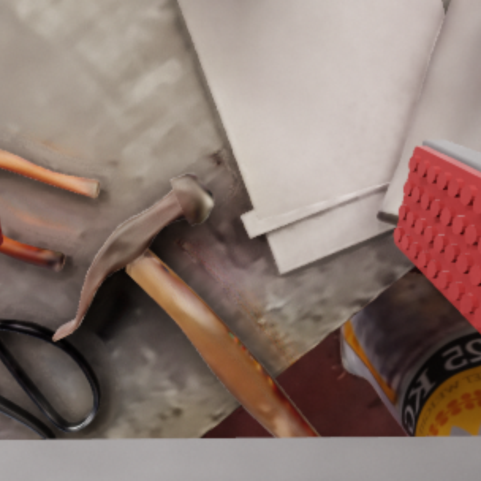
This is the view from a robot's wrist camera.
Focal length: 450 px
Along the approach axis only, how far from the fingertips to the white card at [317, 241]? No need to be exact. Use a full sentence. Along the tool axis, the white card at [317, 241] sits beyond the tool tip by 17 centimetres.
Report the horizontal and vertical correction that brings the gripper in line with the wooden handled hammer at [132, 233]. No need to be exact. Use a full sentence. Getting the TCP in line with the wooden handled hammer takes 4 centimetres left and 8 centimetres down.
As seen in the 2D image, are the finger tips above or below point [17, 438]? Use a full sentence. In the 2D image, the finger tips are above point [17, 438].
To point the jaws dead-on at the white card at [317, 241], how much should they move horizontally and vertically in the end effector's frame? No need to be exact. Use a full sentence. Getting the TCP in line with the white card at [317, 241] takes 8 centimetres right and 10 centimetres down.
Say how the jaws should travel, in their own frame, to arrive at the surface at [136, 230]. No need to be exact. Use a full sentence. The fingertips will meet the surface at [136, 230] after a gripper-frame move of 4 centimetres left, 7 centimetres down and 14 centimetres forward.
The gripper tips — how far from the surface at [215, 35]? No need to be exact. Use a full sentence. Measured at the fingertips, my distance to the surface at [215, 35] is 20 centimetres.
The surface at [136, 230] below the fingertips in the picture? Yes.
